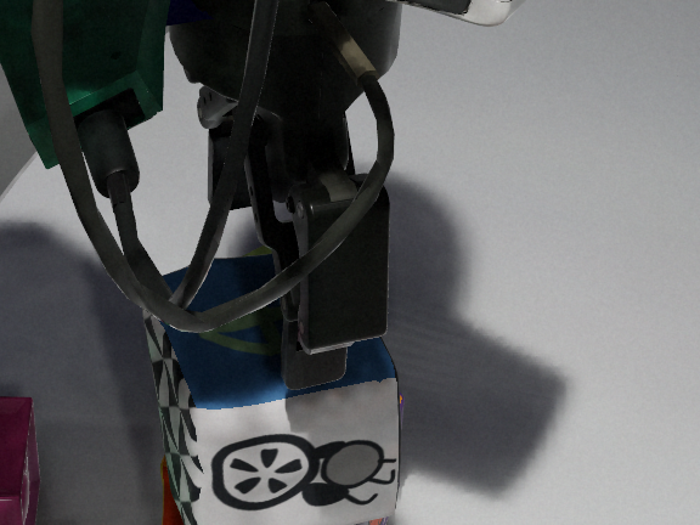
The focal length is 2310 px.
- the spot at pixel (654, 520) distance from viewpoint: 994 mm
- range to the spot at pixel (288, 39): 705 mm
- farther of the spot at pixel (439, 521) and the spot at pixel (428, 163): the spot at pixel (428, 163)
